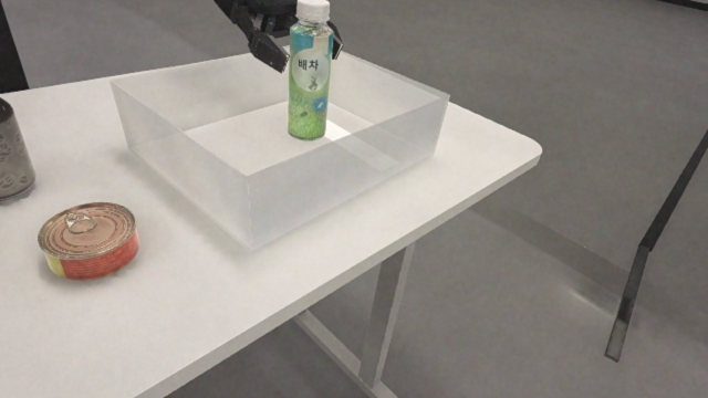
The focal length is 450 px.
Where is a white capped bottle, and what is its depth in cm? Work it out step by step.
Location: (311, 45)
Edges: (304, 140), (313, 15)
Size in pixels = sqrt((313 - 304)**2 + (140 - 15)**2) = 125 px
True size ~ 16.4 cm
Distance = focal length * true size / size in pixels = 450 * 16.4 / 125 = 59.0 cm
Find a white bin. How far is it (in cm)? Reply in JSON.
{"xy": [386, 114], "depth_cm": 67.8}
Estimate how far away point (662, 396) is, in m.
1.272
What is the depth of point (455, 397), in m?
1.199
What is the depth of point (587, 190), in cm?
218.1
